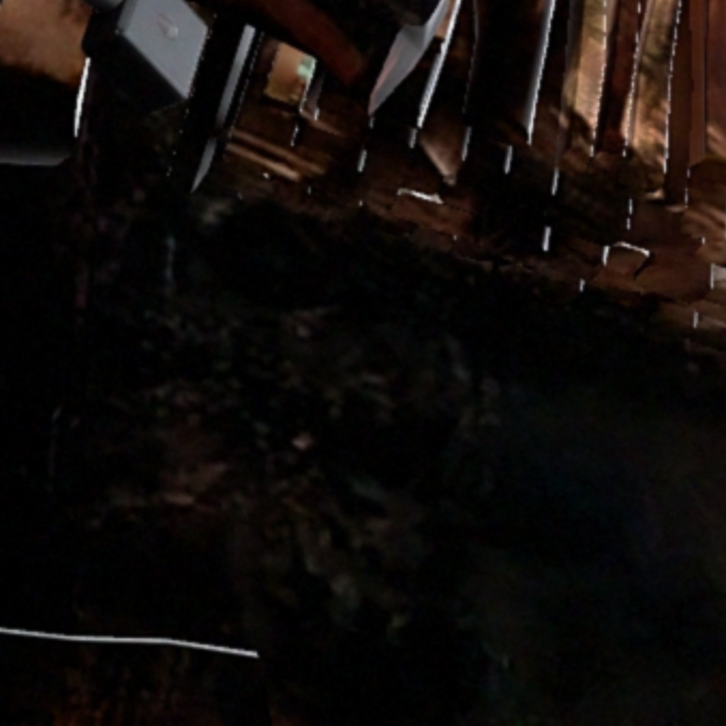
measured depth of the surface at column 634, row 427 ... 1.79 m.
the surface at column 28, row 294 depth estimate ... 0.70 m.
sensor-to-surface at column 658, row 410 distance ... 1.82 m.
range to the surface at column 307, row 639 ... 1.53 m.
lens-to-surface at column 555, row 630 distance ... 1.65 m.
